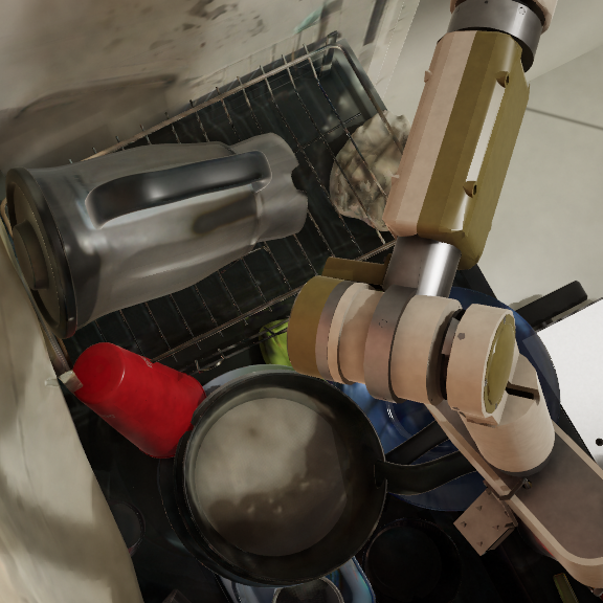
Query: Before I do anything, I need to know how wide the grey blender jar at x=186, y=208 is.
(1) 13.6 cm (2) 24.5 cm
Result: 1
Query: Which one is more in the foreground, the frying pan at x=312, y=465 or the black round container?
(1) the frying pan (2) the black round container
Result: 1
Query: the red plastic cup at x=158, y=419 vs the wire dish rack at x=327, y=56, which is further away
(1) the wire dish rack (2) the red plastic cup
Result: 1
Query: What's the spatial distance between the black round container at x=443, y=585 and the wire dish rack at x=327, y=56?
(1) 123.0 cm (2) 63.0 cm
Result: 2
